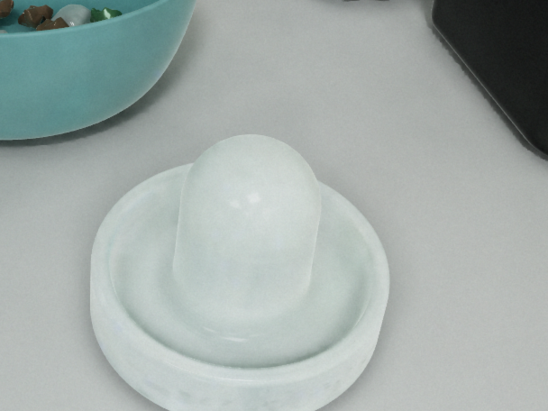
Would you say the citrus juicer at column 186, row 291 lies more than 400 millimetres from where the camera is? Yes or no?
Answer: No
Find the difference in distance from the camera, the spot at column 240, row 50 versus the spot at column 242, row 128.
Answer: Approx. 51 millimetres
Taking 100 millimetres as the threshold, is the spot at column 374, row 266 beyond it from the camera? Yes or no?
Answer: Yes
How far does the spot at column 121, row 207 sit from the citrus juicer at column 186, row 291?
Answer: Approx. 40 millimetres
